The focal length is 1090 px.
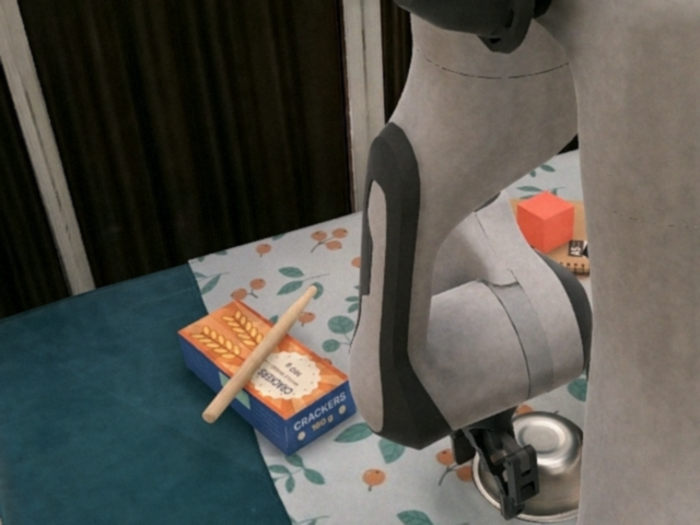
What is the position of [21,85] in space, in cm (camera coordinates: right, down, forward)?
(-45.6, -24.5, 151.9)

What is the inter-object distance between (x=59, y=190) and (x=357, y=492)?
0.778 meters

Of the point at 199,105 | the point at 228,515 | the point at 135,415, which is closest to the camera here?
the point at 228,515

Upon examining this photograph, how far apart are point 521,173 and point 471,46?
9.4 centimetres

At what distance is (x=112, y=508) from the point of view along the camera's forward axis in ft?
3.509

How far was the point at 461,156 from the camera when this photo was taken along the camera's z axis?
633 millimetres

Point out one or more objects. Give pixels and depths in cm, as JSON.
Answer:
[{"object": "wooden stick", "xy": [273, 335], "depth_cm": 116.9}, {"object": "orange cube", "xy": [546, 214], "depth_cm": 131.9}]

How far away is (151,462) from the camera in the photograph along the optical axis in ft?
3.663

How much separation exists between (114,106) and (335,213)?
1.202ft

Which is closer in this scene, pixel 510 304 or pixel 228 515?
pixel 510 304

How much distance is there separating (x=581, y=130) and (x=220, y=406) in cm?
68.0

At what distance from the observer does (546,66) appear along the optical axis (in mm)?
594

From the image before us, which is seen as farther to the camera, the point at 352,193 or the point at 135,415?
the point at 352,193

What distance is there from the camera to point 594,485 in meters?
0.529

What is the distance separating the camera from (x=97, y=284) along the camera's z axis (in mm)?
1723

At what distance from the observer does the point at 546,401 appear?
114.4cm

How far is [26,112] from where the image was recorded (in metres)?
1.539

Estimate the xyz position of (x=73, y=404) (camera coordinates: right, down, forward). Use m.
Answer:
(-0.302, 0.155, 1.196)
